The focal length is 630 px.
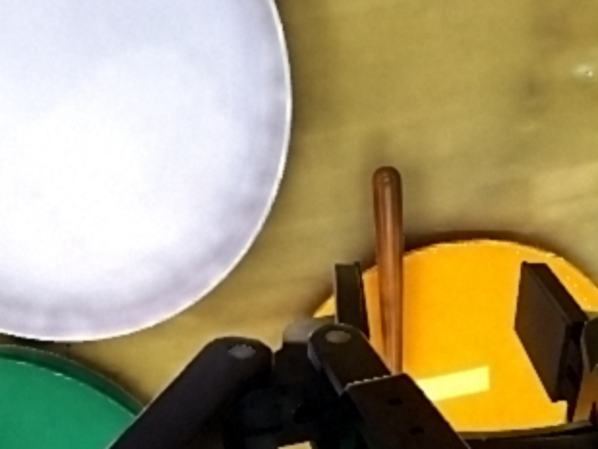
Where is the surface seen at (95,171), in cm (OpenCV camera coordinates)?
(-9.0, -2.3, 26.8)

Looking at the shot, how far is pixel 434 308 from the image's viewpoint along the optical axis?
0.981 feet

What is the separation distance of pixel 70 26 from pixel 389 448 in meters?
0.21

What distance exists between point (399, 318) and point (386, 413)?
196 millimetres

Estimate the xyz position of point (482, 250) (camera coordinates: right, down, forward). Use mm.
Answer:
(85, 13, 282)

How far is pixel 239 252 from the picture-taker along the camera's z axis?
0.874ft

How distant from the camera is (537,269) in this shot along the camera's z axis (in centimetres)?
15.8

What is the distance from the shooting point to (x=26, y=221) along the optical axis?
0.926ft

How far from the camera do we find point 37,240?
0.29 metres

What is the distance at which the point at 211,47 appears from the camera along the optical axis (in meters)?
0.24

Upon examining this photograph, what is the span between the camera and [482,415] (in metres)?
0.34

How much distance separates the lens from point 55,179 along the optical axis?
0.887 feet
